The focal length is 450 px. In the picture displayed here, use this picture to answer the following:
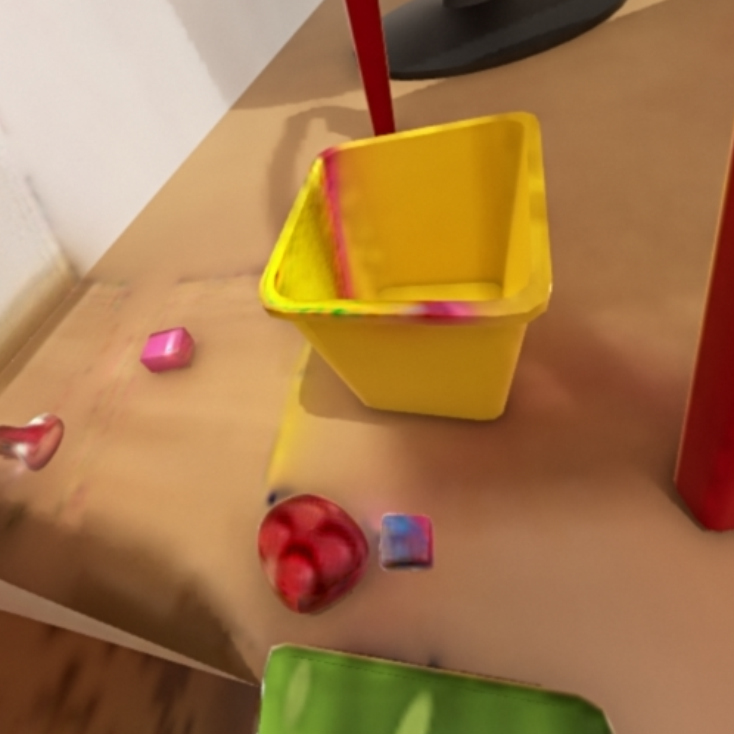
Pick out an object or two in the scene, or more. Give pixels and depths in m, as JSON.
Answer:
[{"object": "yellow container", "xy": [388, 282], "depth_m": 0.331}]

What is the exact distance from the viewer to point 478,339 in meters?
0.187

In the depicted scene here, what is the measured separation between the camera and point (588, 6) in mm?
508

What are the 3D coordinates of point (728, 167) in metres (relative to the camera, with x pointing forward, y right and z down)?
(0.135, 0.099, -0.062)

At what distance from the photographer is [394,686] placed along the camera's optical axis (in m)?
0.168

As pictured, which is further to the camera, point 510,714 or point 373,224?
point 373,224

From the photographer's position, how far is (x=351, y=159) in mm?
260

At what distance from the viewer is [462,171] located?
25.8 centimetres

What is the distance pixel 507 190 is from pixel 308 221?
0.392 feet

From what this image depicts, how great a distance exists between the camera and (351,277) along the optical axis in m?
0.289

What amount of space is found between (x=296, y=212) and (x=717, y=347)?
0.182 meters

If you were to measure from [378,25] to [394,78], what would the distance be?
216 mm

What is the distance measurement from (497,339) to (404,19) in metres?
0.692

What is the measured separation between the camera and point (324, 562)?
21.9 centimetres

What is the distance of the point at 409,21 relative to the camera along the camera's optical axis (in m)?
0.604

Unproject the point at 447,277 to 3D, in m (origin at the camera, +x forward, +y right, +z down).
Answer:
(0.321, 0.049, -0.076)

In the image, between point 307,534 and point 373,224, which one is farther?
point 373,224
